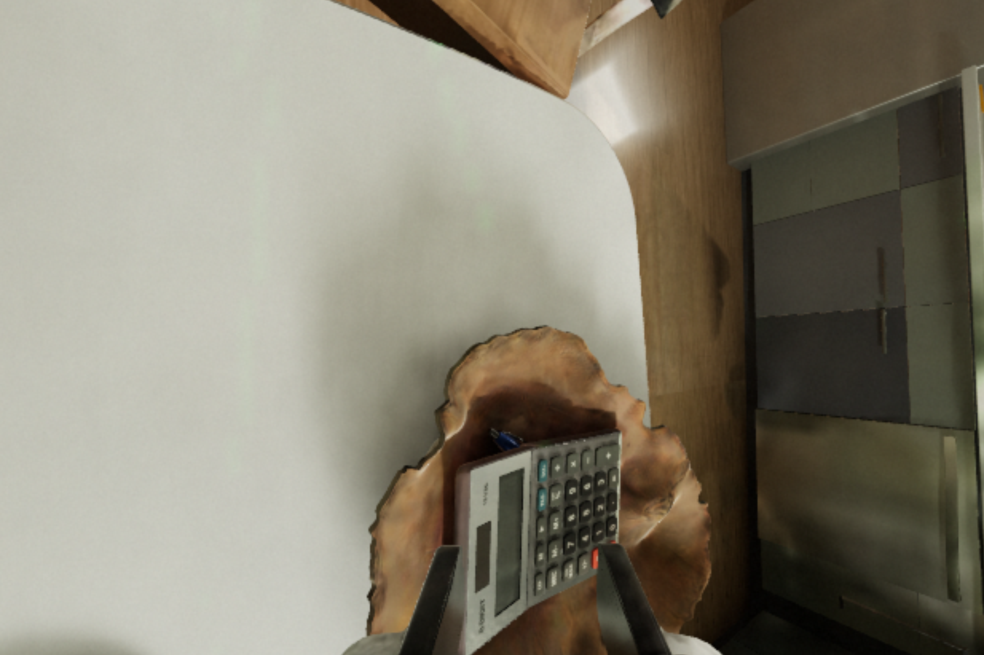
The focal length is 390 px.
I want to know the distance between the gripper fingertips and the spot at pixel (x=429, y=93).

27.3 cm

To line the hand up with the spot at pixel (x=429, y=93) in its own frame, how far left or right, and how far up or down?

left: 6.2 cm / up: 21.3 cm

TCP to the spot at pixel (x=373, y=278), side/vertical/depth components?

left: 8.9 cm / up: 9.2 cm / forward: 12.4 cm

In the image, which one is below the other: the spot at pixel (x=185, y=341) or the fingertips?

the fingertips

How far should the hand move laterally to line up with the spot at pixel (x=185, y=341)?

left: 15.4 cm

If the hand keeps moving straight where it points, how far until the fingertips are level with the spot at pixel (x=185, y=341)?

7.0 cm

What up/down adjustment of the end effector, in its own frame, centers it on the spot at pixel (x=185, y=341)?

up: 5.9 cm

